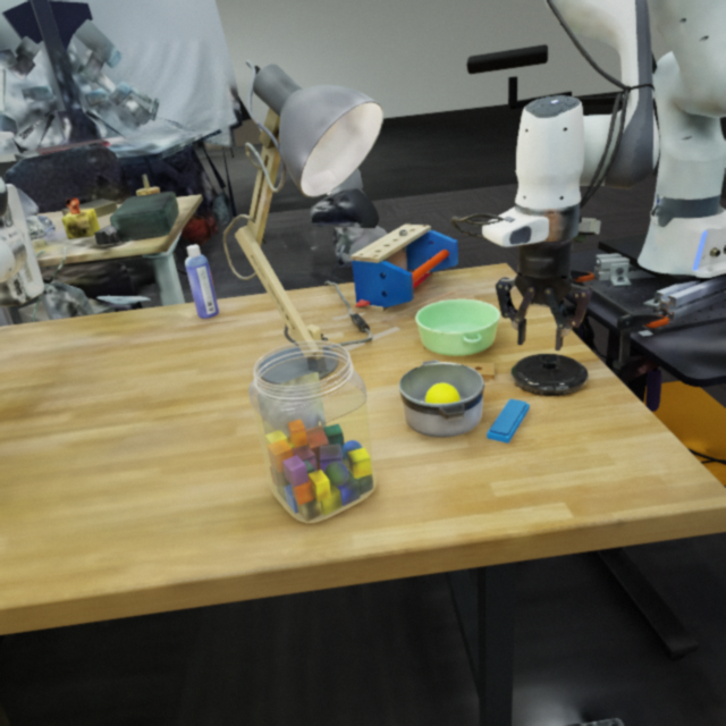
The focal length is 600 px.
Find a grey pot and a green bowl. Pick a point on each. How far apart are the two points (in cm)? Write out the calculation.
Grey pot: at (416, 419), depth ≈ 86.1 cm
Green bowl: at (464, 329), depth ≈ 117.0 cm
Difference in the image plane ≈ 19.1 cm
Depth difference = 117.0 − 86.1 = 30.9 cm
Distance = √(difference in the image plane² + depth difference²) = √(19.1² + 30.9²) = 36.3 cm
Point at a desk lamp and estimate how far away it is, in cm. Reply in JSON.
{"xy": [330, 134], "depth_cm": 86.4}
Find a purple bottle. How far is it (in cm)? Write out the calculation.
Position in the image: (200, 296)
Edge pixels: (195, 257), (210, 317)
Apparent size = √((210 − 195)² + (317 − 257)²) = 62 px
Real size ≈ 13.9 cm
Depth = focal length × real size ÷ apparent size = 600 × 13.9 ÷ 62 = 134.5 cm
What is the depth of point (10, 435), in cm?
99.0
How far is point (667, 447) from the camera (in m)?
0.794
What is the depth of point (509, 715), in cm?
109.8
